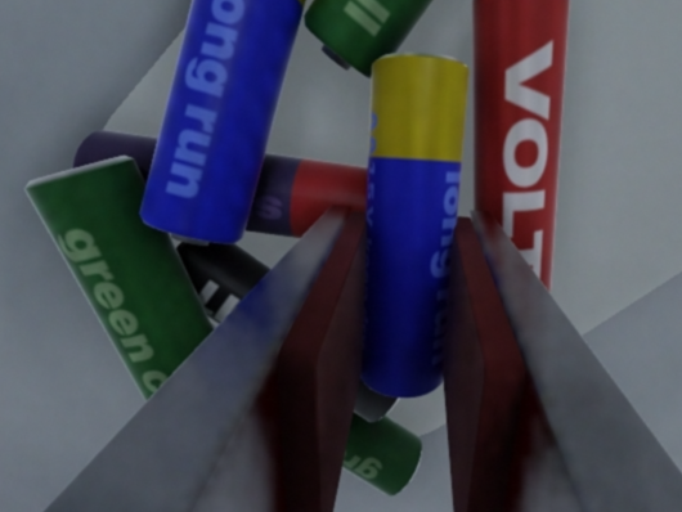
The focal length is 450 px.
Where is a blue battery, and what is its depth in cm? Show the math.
Location: (429, 125)
Endpoints: (393, 397), (422, 52)
Span in the image = √((422 − 393)² + (397 − 52)²) = 346 px
Real span ≈ 4.8 cm
Distance from the camera = focal length × real span ÷ span in the image = 450 × 4.8 ÷ 346 = 6.2 cm
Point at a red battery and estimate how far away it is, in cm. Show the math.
Location: (521, 188)
Endpoints: (472, 137), (560, 137)
Span in the image = 560 − 472 = 88 px
Real span ≈ 1.3 cm
Distance from the camera = focal length × real span ÷ span in the image = 450 × 1.3 ÷ 88 = 6.6 cm
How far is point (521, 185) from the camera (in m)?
0.069
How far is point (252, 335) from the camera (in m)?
0.035
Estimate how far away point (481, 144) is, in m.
0.070
